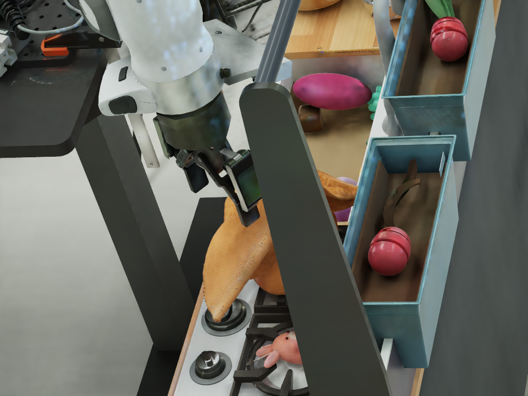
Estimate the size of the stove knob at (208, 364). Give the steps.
Real size: about 3.5 cm
Endpoints: (198, 376), (219, 354)
Size in pixels = sqrt((219 - 198)^2 + (376 - 354)^2) = 30 px
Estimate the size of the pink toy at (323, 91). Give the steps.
Real size: about 10.4 cm
Endpoints: (293, 91), (371, 91)
Size in pixels = 371 - 293 = 78 px
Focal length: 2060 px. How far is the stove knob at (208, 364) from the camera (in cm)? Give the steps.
Depth = focal length * real size / size in pixels = 2060 * 3.5 / 30 = 240.3 cm
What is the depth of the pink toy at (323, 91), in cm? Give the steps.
Depth = focal length * real size / size in pixels = 2060 * 10.4 / 78 = 274.7 cm
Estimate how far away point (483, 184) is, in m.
2.70
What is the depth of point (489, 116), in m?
2.75
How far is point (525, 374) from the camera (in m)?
2.94
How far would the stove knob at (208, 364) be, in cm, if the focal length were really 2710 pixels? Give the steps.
Depth = focal length * real size / size in pixels = 2710 * 3.5 / 30 = 316.2 cm
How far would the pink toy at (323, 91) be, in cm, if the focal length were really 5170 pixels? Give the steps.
Depth = focal length * real size / size in pixels = 5170 * 10.4 / 78 = 689.3 cm
